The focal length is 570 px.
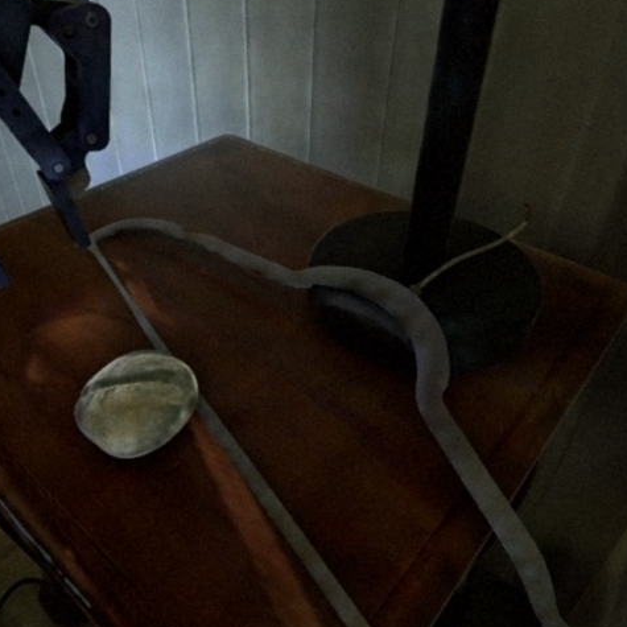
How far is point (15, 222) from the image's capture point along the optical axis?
1.458 feet

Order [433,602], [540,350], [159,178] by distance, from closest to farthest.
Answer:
1. [433,602]
2. [540,350]
3. [159,178]

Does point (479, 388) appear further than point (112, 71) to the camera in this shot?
No

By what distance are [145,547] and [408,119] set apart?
1.344 ft

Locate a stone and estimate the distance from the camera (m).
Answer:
[144,380], 0.278 m

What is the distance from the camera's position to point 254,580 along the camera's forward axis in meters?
0.235

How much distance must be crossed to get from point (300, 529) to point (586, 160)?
0.355m

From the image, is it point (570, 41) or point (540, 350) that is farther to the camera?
point (570, 41)

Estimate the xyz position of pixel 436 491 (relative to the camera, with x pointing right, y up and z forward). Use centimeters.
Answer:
(5.7, -8.3, 27.0)

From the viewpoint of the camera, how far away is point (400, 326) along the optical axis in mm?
322

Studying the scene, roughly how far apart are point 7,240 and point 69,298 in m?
0.099

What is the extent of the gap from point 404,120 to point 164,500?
38.9cm

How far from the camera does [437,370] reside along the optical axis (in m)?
0.291

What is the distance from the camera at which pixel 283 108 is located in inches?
22.77

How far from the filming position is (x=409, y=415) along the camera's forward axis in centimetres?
30.5

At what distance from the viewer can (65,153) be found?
9.50 inches

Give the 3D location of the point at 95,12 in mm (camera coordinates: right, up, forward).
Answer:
(-85, 118, 214)

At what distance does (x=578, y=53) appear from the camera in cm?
40.6
